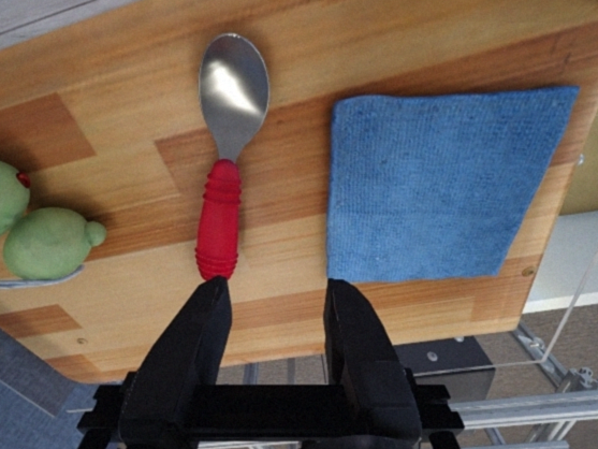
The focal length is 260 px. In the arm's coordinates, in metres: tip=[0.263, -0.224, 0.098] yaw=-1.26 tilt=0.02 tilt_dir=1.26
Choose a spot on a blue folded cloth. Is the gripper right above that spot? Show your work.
Blue folded cloth: at (421, 186)
Where the gripper would land: (280, 228)
Gap right in the image ≈ 0.071 m
Gap up in the image ≈ 0.030 m
Image right, in the arm's axes = (cos(yaw), sin(yaw)) = (cos(-1.26), sin(-1.26)) = (0.306, -0.952)
Image up, in the arm's axes = (-sin(yaw), cos(yaw)) = (0.952, 0.306)
Move = gap right · image right + gap up · image up = 0.071 · (0.306, -0.952) + 0.030 · (0.952, 0.306) = (0.050, -0.058) m
Target = tip + move = (0.263, -0.224) + (0.050, -0.058) = (0.313, -0.282) m
Length of the move = √(0.050² + (-0.058)²) = 0.077 m
Lined up (within 0.02 m)? 0.077 ≥ 0.02, so no
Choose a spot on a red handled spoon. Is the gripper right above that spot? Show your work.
Red handled spoon: at (227, 113)
Where the gripper would land: (280, 228)
Gap right in the image ≈ -0.023 m
Gap up in the image ≈ 0.062 m
Image right, in the arm's axes = (cos(yaw), sin(yaw)) = (cos(-1.26), sin(-1.26)) = (0.306, -0.952)
Image up, in the arm's axes = (-sin(yaw), cos(yaw)) = (0.952, 0.306)
Move = gap right · image right + gap up · image up = -0.023 · (0.306, -0.952) + 0.062 · (0.952, 0.306) = (0.052, 0.041) m
Target = tip + move = (0.263, -0.224) + (0.052, 0.041) = (0.315, -0.183) m
Length of the move = √(0.052² + 0.041²) = 0.066 m
Lined up (within 0.02 m)? 0.066 ≥ 0.02, so no
